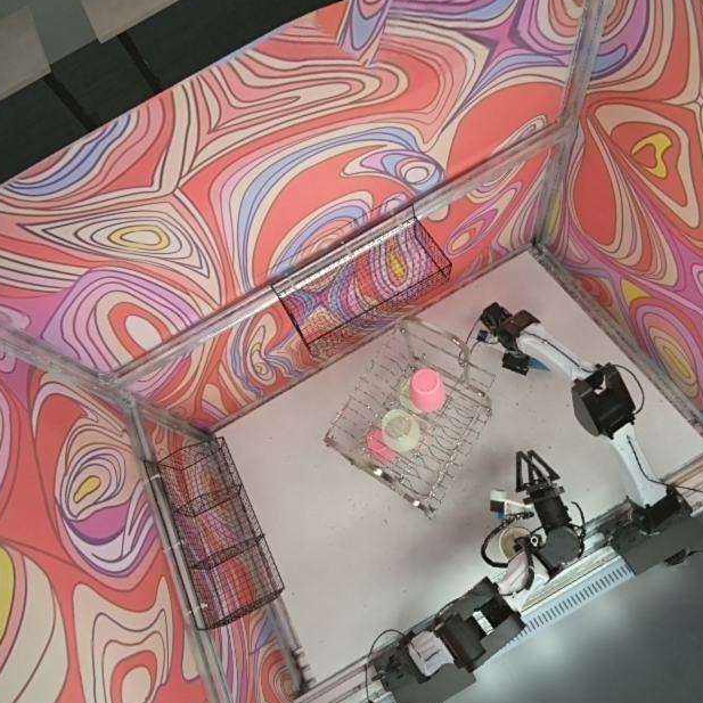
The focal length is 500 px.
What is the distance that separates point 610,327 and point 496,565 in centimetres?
73.9

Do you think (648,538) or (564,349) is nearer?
(564,349)

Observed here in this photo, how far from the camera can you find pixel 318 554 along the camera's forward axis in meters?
1.306

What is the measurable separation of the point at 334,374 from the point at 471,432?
42.4 centimetres

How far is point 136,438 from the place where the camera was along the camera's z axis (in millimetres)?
1113

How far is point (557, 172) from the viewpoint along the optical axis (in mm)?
1285

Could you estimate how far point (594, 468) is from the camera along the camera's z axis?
4.130 ft

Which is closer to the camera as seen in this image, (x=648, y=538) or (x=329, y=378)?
(x=648, y=538)

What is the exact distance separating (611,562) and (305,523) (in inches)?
29.07

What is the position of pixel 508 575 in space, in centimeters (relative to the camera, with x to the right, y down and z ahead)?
(27.9, 40.0, 91.0)

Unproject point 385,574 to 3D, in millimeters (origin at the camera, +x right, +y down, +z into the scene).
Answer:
(83, 554, 1258)

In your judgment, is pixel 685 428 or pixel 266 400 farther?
pixel 266 400

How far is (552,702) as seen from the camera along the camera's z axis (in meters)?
1.107

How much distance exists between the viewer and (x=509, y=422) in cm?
134.0

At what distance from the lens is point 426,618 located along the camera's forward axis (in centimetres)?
121.5

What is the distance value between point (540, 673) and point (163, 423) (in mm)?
1072

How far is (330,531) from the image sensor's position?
52.04 inches
